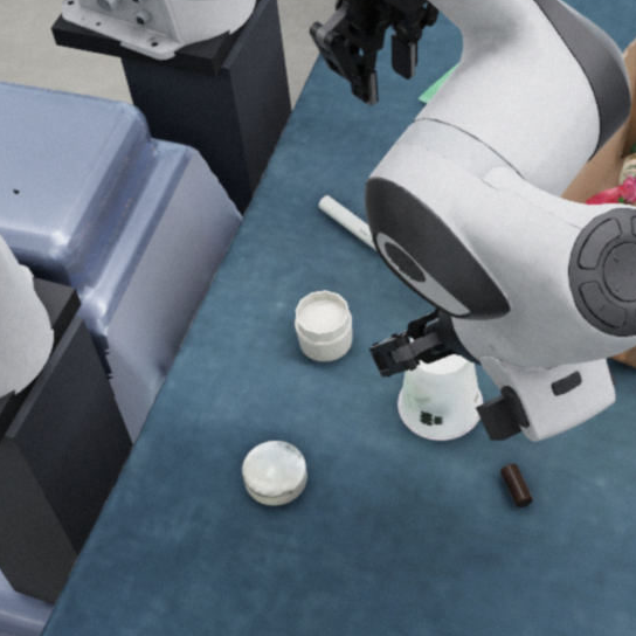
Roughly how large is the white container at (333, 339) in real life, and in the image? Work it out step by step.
Physical size: about 6.3 cm
Edge pixels: (323, 291), (323, 360)
Size in the image = 360 - 291 = 69 px
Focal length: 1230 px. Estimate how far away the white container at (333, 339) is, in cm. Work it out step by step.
Distance from the camera = focal length * physical size / size in the image = 1230 * 6.3 / 69 = 112.3 cm
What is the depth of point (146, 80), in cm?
143.5
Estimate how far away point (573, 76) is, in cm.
69.2
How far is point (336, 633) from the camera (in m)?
0.967
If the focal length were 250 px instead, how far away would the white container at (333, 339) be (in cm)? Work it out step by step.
Distance from the camera = focal length * physical size / size in the image = 250 * 6.3 / 69 = 22.8 cm
